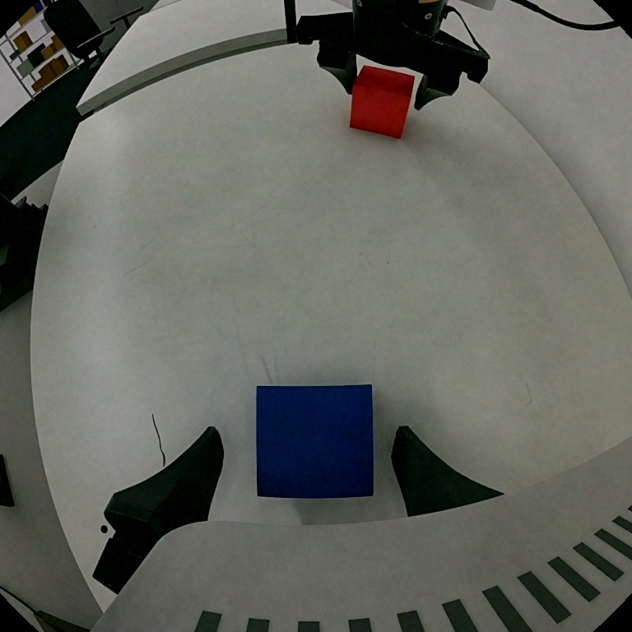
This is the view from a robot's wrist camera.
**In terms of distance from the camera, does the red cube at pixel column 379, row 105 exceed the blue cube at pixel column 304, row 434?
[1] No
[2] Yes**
[2]

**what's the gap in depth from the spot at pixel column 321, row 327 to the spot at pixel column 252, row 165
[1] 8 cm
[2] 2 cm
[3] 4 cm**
[3]

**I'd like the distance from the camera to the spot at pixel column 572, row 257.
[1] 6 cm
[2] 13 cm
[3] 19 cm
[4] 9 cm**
[3]

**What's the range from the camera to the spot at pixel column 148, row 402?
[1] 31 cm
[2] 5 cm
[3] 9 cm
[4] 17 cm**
[4]

